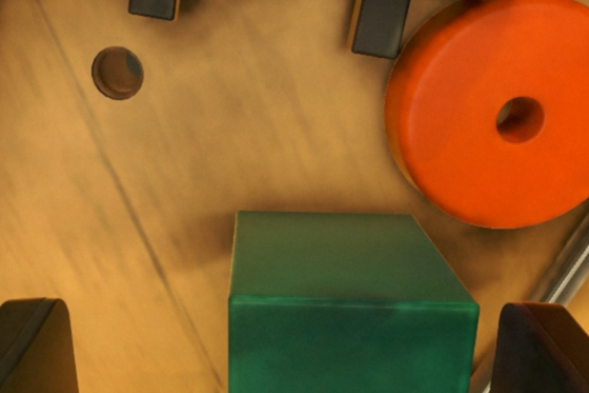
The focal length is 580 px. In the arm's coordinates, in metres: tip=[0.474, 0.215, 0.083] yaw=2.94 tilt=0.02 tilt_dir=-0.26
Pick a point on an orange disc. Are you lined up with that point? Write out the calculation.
Orange disc: at (540, 53)
Going straight down, the gripper lands at: (282, 260)
Offset right in the picture ≈ 0.038 m
Offset up in the picture ≈ 0.039 m
Picture right, in the arm's axes = (cos(yaw), sin(yaw)) = (cos(2.94), sin(2.94)) = (-0.980, 0.200)
Picture up, in the arm's axes = (-sin(yaw), cos(yaw)) = (-0.200, -0.980)
Move = offset right · picture right + offset up · picture up = 0.038 · (-0.980, 0.200) + 0.039 · (-0.200, -0.980) = (-0.045, -0.031) m
Goal = tip + move = (0.474, 0.215) + (-0.045, -0.031) = (0.429, 0.184) m
Length of the move = √((-0.045)² + (-0.031)²) = 0.055 m
Lined up (within 0.02 m)? 0.055 ≥ 0.02, so no
